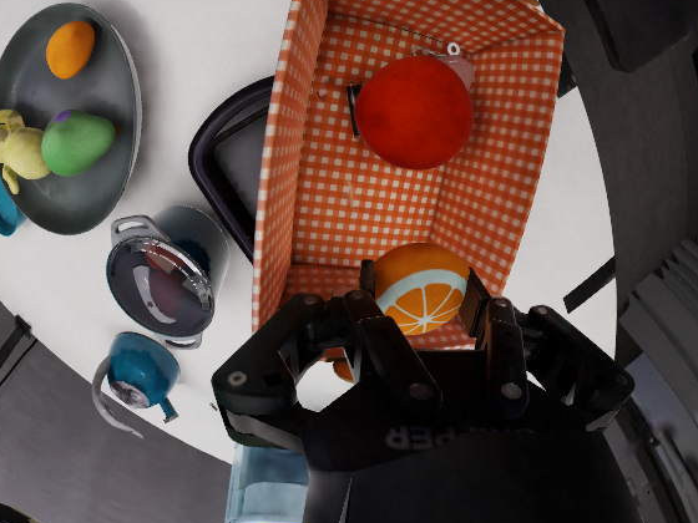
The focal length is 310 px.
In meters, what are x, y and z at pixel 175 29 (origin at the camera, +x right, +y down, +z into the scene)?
(-0.156, -0.208, 0.197)

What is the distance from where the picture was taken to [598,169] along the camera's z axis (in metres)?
0.292

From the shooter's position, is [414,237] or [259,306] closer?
[259,306]

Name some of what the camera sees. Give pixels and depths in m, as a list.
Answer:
- teal toy kettle (146, 372): 0.354 m
- green pear-shaped toy (82, 147): 0.196 m
- red toy fruit (420, 123): 0.160 m
- pale yellow toy food (16, 153): 0.173 m
- saucepan lid (172, 284): 0.232 m

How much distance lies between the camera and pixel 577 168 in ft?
0.955

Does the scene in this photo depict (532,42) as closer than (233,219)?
Yes

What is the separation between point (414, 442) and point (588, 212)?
0.407 metres

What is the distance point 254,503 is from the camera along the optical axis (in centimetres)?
32.9

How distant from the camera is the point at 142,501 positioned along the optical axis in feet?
2.107

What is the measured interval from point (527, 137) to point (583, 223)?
0.236 m

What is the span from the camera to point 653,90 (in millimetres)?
837

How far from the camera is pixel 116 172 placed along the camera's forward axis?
0.255m

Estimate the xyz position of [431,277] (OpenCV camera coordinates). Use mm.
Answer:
(38, 7, 141)

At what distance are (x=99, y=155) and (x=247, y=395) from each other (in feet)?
0.929

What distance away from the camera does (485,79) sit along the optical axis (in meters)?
0.209

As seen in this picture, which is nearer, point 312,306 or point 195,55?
point 312,306

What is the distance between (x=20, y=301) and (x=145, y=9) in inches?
20.87

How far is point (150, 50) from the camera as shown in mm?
203
